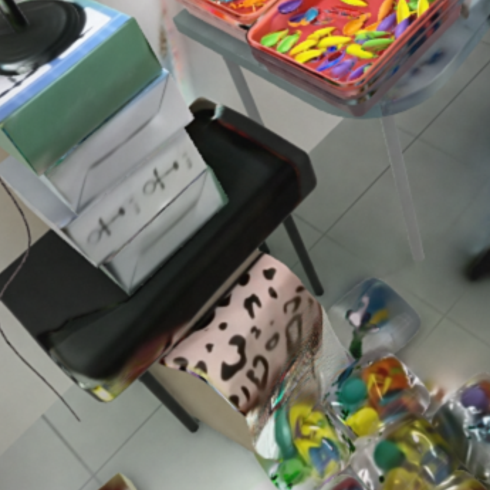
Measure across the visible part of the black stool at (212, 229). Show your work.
True span: about 44.0 cm
Edge pixels: (73, 382), (292, 143)
Span in the image = sqrt((292 - 73)^2 + (382 - 143)^2) = 324 px
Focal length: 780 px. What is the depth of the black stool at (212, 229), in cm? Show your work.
Depth = focal length * true span / span in the image = 780 * 44.0 / 324 = 105.9 cm
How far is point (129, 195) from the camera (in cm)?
97.7
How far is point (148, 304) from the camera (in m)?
1.048
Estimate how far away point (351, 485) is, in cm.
121.2
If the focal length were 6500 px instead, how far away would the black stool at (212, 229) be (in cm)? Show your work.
Depth = focal length * true span / span in the image = 6500 * 44.0 / 324 = 882.7 cm
